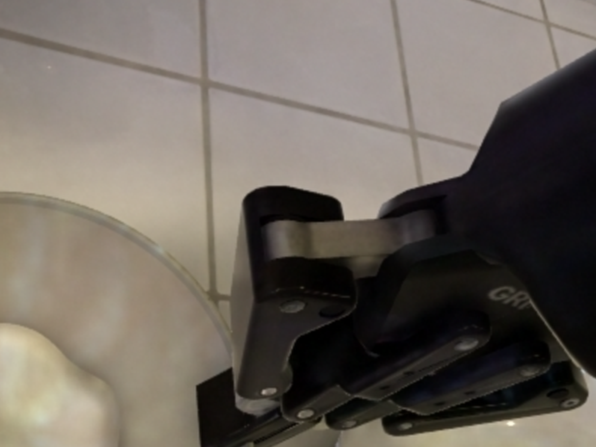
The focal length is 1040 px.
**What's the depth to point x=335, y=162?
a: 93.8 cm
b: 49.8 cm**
b

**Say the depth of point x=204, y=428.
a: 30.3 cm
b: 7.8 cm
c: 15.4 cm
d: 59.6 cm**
a

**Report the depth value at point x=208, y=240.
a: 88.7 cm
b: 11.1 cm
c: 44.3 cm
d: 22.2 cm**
c

